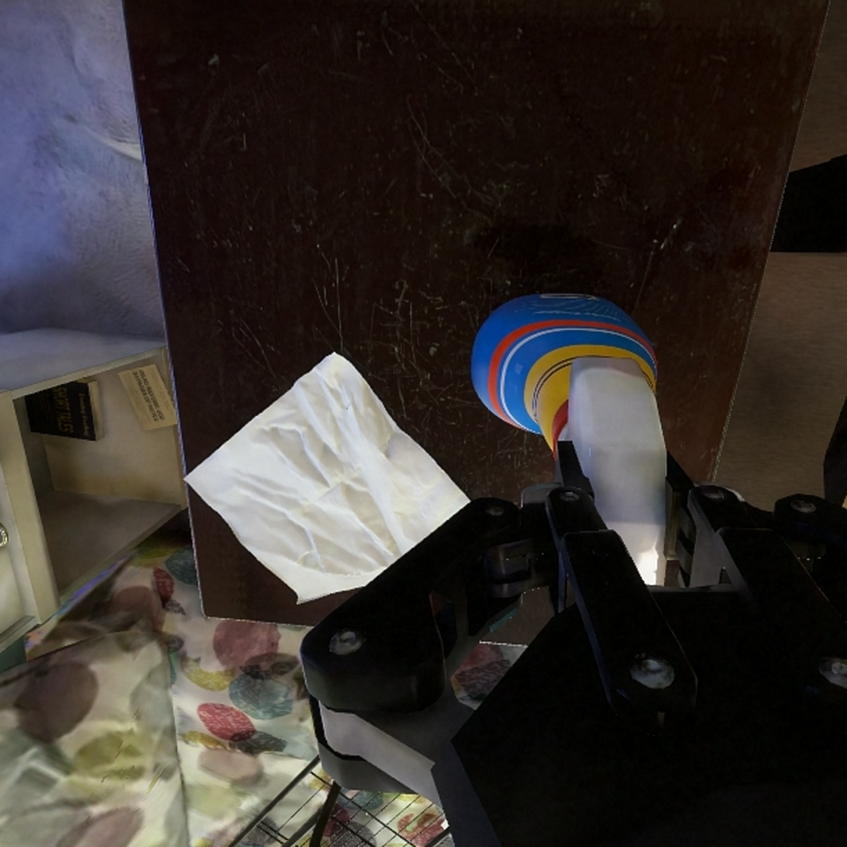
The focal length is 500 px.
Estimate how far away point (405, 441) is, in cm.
44.5
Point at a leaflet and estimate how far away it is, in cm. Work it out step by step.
Location: (153, 412)
Endpoints: (137, 368), (162, 426)
Apparent size = sqrt((162 - 137)^2 + (426 - 368)^2) = 63 px
Real size: about 14.7 cm
Depth = focal length * real size / apparent size = 500 * 14.7 / 63 = 116.7 cm
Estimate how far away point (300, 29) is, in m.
0.352
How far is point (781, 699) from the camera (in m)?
0.071
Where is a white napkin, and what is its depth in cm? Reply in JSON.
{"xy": [329, 516], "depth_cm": 47.6}
